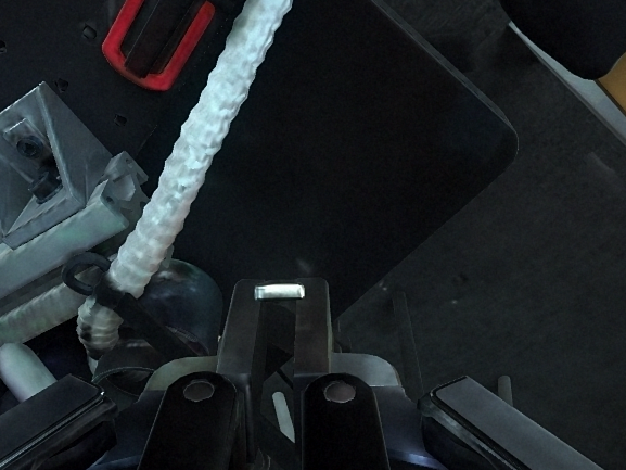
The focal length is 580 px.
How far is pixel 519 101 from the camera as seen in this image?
1.096 metres

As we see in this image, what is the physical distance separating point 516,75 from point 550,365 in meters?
0.829

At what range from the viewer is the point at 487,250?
1299 mm

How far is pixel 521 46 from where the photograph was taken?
3.401 ft

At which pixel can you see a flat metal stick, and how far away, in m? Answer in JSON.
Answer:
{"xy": [275, 293], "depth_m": 0.121}

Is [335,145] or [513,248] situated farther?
[513,248]

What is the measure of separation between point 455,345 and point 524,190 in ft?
1.537

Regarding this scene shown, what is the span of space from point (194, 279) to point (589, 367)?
1.518 meters

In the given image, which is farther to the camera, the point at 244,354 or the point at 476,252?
the point at 476,252

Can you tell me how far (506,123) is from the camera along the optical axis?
259mm

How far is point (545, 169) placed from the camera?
1.182 meters

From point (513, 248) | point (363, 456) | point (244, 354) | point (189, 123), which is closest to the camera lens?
point (363, 456)

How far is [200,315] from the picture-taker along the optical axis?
275mm

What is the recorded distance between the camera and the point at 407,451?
0.282 ft

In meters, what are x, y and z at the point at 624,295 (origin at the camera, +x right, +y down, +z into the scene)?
(0.751, 0.147, 1.387)

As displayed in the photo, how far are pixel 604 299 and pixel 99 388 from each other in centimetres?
150.6

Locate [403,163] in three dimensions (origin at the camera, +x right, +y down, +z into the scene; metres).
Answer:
(0.042, -0.033, 0.269)

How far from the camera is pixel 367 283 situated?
12.27 inches
